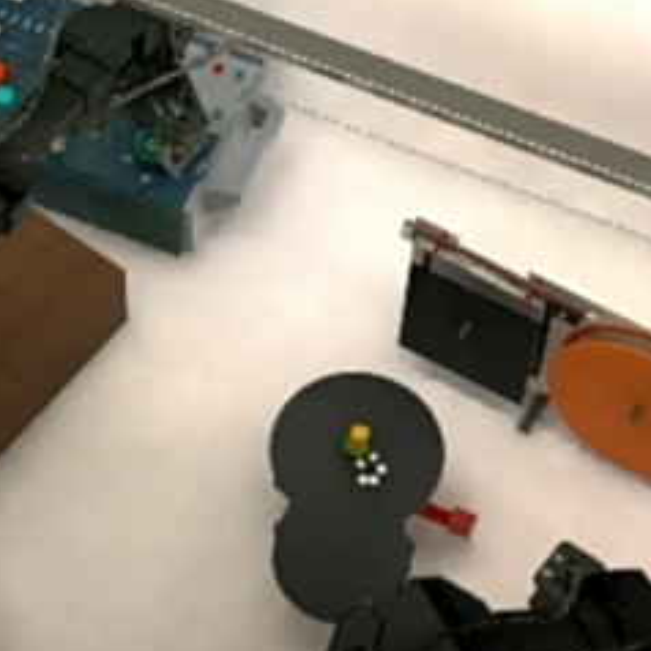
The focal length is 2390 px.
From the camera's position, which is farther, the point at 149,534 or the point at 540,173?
the point at 540,173

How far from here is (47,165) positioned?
2439 millimetres

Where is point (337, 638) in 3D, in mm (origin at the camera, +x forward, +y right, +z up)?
(1679, 8, -218)

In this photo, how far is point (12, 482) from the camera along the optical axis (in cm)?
233.9

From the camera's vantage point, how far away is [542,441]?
2.39m

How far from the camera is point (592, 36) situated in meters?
2.30

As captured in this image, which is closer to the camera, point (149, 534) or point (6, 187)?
point (6, 187)

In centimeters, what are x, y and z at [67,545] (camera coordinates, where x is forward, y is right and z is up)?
(230.6, -24.8, -21.1)

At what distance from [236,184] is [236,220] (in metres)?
0.09

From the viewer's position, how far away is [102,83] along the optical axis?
2.16 m

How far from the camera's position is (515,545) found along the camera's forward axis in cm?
232.7

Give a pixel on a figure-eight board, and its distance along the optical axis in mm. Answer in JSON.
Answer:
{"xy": [367, 551], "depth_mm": 2211}

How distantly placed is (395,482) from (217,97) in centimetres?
49.0

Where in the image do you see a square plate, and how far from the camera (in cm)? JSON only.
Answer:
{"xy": [430, 321], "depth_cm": 234.1}

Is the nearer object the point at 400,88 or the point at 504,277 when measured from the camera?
the point at 400,88

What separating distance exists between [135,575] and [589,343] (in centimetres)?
48.5

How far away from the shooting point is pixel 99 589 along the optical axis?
2.28 metres

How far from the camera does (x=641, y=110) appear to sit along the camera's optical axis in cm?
236.2

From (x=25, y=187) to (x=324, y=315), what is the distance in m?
0.48
